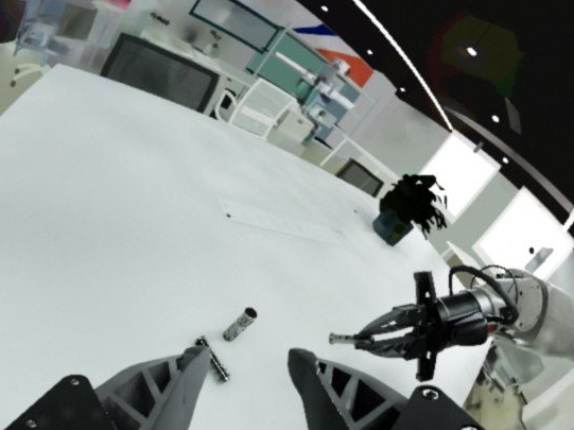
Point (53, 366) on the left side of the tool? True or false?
True.
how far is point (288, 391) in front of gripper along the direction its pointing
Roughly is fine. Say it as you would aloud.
Eight inches.
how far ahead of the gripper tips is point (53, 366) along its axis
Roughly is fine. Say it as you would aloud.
Three inches.
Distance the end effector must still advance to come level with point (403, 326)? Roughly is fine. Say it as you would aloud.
Seven inches.
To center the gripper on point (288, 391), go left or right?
Right.
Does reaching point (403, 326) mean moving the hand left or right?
Right.
